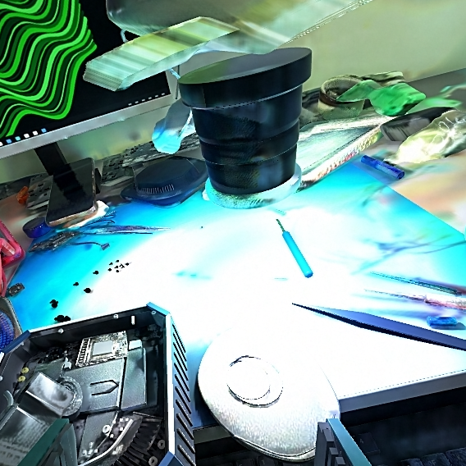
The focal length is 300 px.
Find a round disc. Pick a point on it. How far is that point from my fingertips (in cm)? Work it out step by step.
Where the fingertips would meet: pixel (197, 450), depth ≈ 10.1 cm
Round disc: pixel (276, 422), depth ≈ 17.7 cm
Ahead = object depth − fingertip depth = 17.7 − 10.1 = 7.6 cm
Right of the fingertips ≈ 4.4 cm
Down from the fingertips ≈ 2.8 cm
Straight-line distance = √(ahead² + right² + down²) = √(7.6² + 4.4² + 2.8²) = 9.2 cm
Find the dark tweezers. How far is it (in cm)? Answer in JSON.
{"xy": [382, 325], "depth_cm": 21.2}
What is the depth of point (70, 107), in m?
0.444
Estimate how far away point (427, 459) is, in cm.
27.7
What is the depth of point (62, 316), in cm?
29.0
